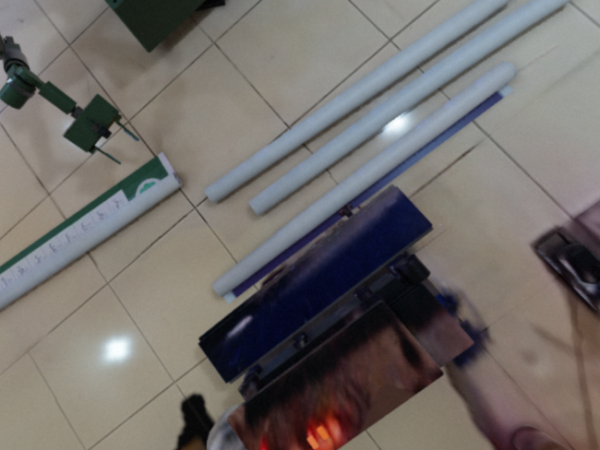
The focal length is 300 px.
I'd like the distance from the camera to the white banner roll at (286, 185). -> roughly 0.909 m
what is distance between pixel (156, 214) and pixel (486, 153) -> roughly 1.028 m
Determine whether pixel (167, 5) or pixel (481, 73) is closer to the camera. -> pixel (167, 5)
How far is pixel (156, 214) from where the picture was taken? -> roughly 0.947 m
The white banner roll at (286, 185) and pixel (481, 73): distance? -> roughly 0.653 m
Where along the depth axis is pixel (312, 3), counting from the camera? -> roughly 0.993 m
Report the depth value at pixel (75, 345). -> roughly 0.917 m
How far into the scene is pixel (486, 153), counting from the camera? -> roughly 0.963 m
